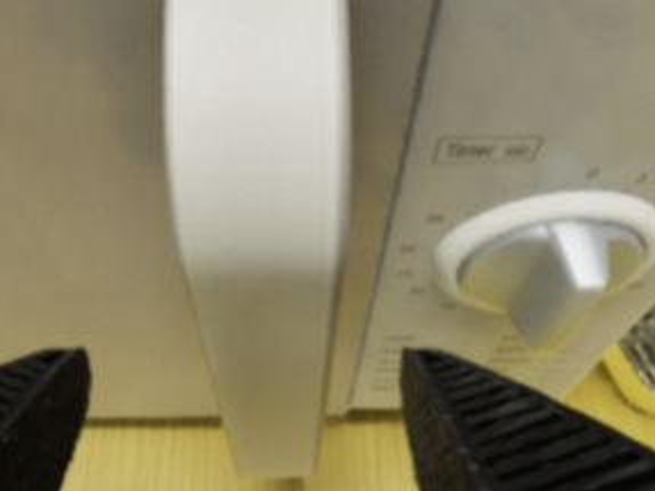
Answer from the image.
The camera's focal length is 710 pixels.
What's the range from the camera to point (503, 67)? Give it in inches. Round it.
Roughly 4 in from the viewpoint.
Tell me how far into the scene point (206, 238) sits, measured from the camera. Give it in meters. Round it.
Approximately 0.09 m.
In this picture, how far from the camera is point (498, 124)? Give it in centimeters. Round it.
It's roughly 12 cm from the lens.
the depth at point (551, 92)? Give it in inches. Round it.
The camera is 5 in from point (551, 92).
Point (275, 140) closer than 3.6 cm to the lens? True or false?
False.
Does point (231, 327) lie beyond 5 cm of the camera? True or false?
True.
